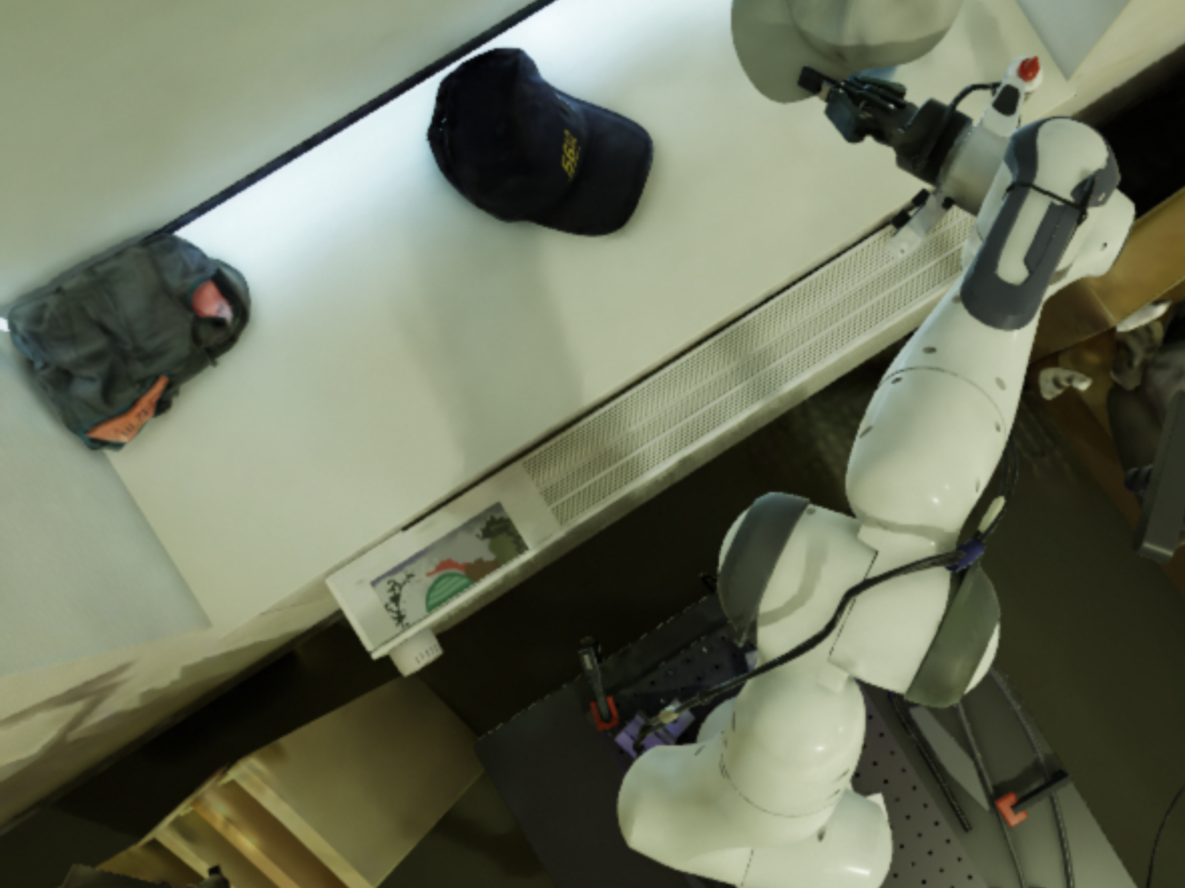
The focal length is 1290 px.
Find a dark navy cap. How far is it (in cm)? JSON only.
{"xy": [519, 173], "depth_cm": 150.9}
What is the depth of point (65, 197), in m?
1.327
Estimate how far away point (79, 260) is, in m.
1.472
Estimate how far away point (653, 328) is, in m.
1.577
